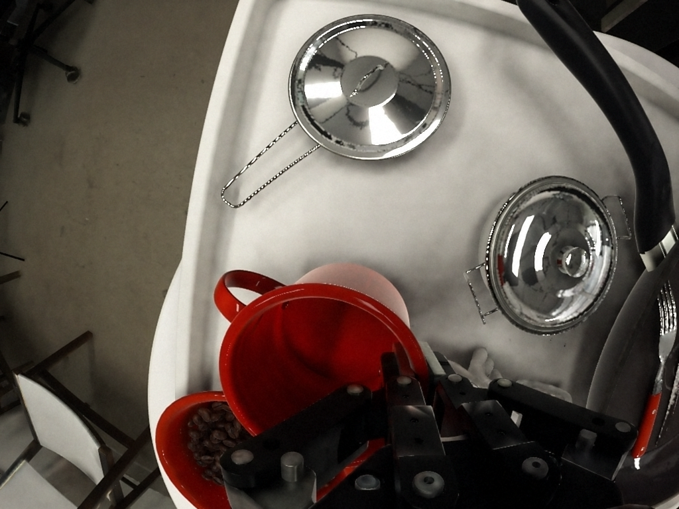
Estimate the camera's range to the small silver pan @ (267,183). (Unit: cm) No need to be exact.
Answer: ~20 centimetres
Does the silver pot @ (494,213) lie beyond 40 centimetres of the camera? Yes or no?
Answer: no
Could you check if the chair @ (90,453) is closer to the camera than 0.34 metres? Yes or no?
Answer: no
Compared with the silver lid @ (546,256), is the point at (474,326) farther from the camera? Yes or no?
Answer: yes
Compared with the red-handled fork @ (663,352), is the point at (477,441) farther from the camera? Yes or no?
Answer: no
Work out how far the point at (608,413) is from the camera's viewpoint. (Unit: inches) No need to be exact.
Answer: ~8 inches
